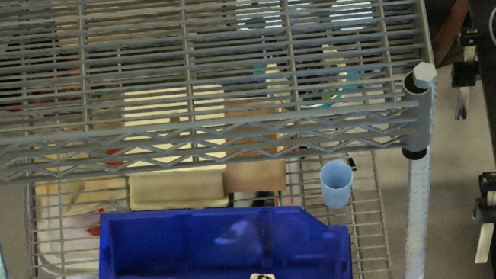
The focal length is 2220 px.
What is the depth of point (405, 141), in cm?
245.8
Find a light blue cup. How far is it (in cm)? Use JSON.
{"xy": [334, 175], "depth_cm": 333.8}
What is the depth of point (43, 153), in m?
2.40
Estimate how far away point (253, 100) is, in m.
2.43
